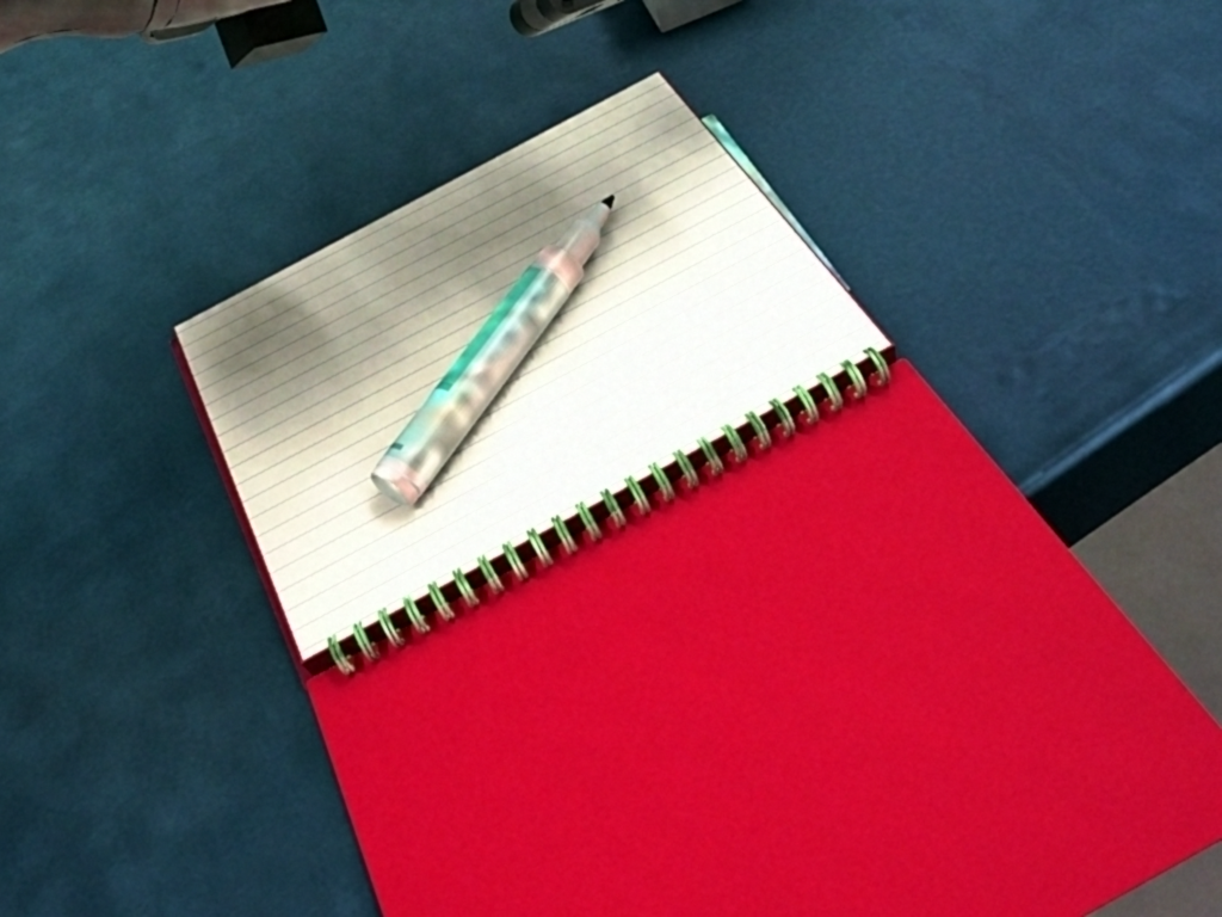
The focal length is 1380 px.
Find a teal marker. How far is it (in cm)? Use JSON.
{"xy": [399, 484], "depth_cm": 42.3}
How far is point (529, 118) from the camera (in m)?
0.542
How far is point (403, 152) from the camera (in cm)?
54.9
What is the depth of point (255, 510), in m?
0.448
